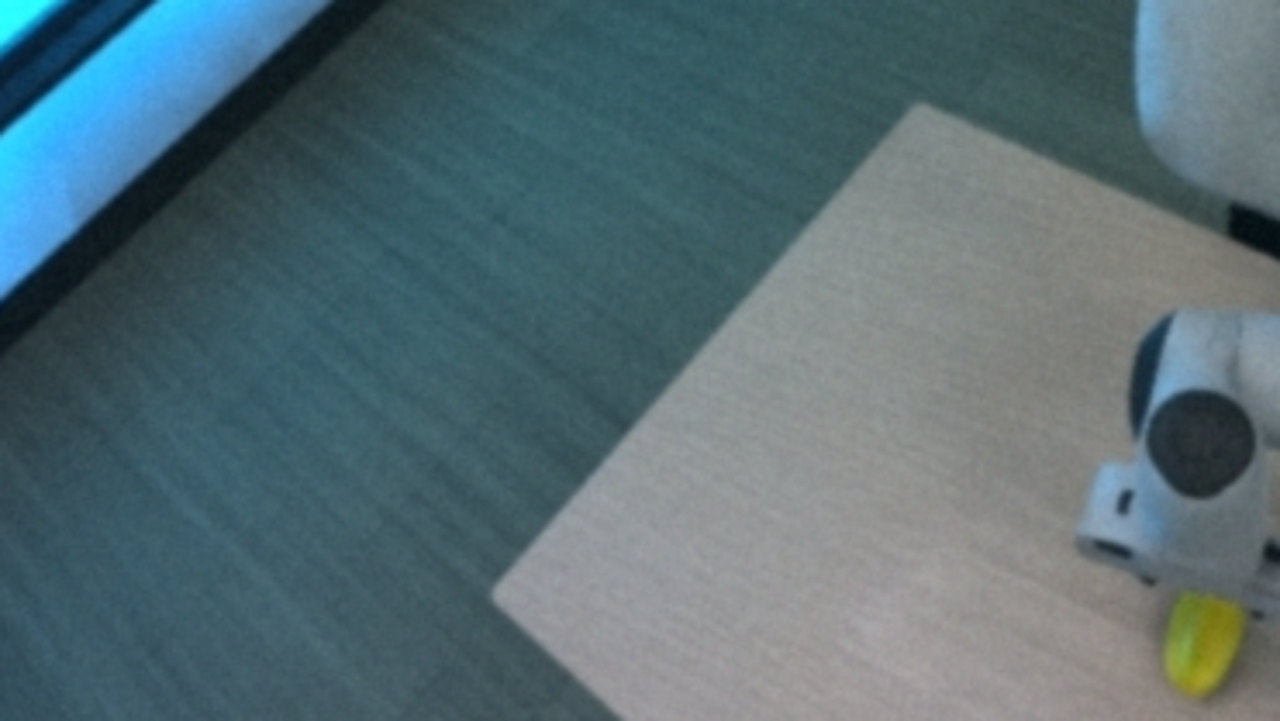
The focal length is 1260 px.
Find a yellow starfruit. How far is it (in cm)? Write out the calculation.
Pixel: (1188, 643)
Endpoints: (1166, 639), (1234, 653)
Span in pixels = sqrt((1234 - 1166)^2 + (653 - 639)^2) = 69 px
Physical span: about 5.8 cm
Depth = focal length * physical span / span in pixels = 1260 * 5.8 / 69 = 105.9 cm
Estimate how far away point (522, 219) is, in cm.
259.9
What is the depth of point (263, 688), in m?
2.148
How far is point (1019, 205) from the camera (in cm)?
145.4
